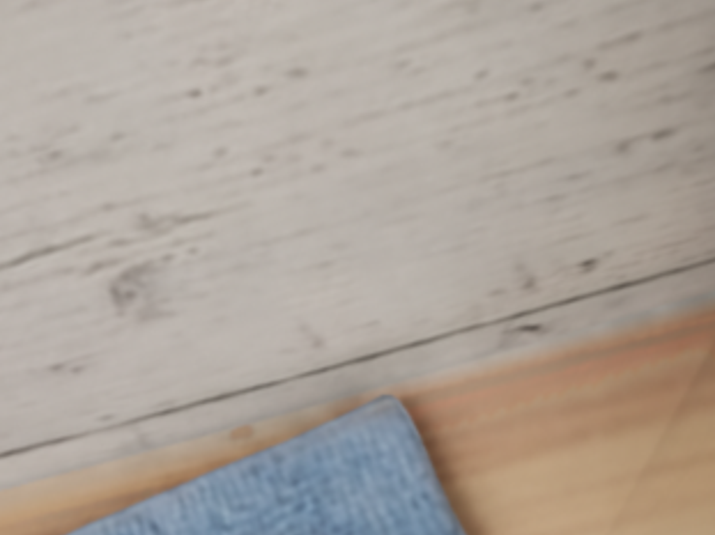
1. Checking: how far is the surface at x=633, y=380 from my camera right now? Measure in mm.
235 millimeters from the camera.
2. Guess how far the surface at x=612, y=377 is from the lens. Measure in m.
The depth is 0.236 meters.
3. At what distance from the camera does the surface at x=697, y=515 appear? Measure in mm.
It's 221 millimeters away.
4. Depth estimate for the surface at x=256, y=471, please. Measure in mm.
Depth: 229 millimeters.
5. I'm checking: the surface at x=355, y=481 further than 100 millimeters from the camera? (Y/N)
Y.
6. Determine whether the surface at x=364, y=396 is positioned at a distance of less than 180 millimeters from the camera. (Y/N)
N.
